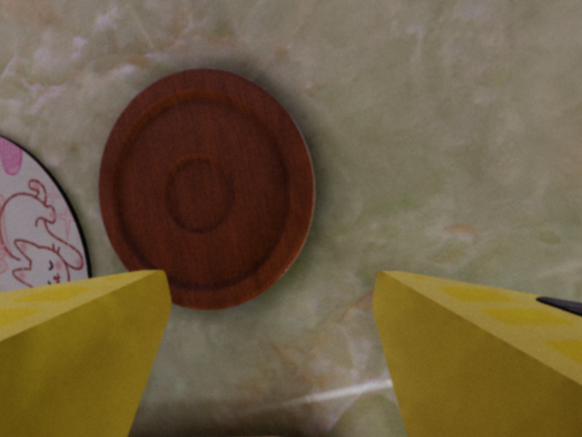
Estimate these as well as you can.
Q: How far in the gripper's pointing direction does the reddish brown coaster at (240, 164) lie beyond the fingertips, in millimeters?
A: 55
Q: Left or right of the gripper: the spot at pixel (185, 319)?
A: left
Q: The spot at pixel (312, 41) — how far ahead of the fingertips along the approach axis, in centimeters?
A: 7.6
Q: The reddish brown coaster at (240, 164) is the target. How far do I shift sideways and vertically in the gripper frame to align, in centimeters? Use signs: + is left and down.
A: +1.5, -2.5
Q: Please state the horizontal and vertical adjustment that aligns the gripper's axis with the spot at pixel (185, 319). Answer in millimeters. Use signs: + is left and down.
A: +49, +55
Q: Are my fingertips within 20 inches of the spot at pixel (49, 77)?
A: Yes
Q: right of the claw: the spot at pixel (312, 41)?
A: Yes
